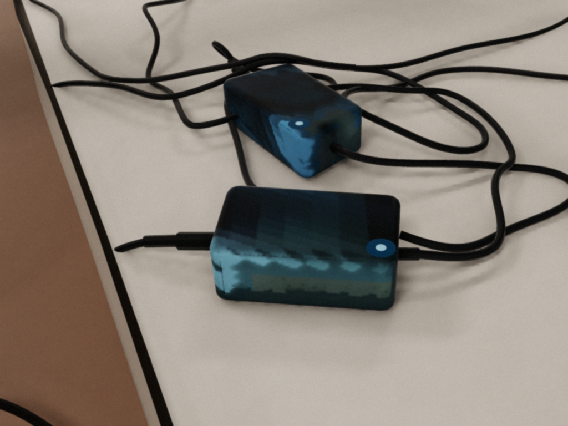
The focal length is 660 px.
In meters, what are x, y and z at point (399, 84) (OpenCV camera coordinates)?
(0.080, -0.089, 0.458)

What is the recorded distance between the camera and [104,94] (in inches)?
19.08

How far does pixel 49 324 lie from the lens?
0.282m

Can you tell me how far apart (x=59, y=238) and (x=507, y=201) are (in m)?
0.232

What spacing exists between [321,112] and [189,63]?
0.182m

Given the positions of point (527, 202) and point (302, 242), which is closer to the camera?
point (302, 242)

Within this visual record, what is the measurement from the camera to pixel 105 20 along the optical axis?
61.1cm

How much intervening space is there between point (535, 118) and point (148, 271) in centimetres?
26.3

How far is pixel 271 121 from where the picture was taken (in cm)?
38.2

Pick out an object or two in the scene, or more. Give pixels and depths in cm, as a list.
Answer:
- power adapter (307,121): 37.2 cm

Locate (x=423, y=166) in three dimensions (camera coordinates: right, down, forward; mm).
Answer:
(76, -26, 362)

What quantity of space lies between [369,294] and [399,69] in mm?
258

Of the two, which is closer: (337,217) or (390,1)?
(337,217)

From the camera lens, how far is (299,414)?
0.250 meters

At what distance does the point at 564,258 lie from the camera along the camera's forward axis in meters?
0.314

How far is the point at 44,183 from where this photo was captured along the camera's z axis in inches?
14.64

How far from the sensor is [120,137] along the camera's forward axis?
430 millimetres

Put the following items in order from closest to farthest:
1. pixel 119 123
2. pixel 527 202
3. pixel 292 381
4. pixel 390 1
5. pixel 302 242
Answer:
1. pixel 292 381
2. pixel 302 242
3. pixel 527 202
4. pixel 119 123
5. pixel 390 1
